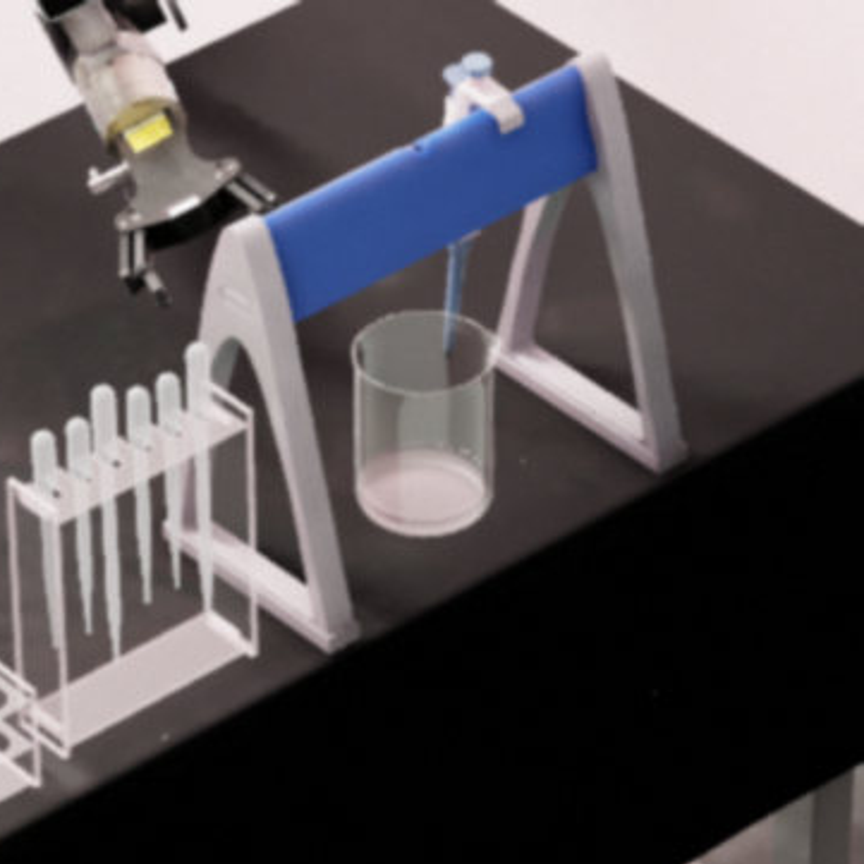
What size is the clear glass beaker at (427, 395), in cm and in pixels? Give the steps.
Actual size ~ 14.3 cm
Edge pixels: (427, 311), (427, 535)
Size in the image = 535 - 311 = 224 px
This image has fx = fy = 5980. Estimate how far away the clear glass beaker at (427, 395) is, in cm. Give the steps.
Distance from the camera = focal length * actual size / size in the image = 5980 * 14.3 / 224 = 381.8 cm
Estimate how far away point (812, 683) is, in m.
4.06
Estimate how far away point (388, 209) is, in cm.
368.0
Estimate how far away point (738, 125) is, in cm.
459.8
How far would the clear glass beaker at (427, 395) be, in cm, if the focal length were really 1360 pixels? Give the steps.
Distance from the camera = focal length * actual size / size in the image = 1360 * 14.3 / 224 = 86.8 cm
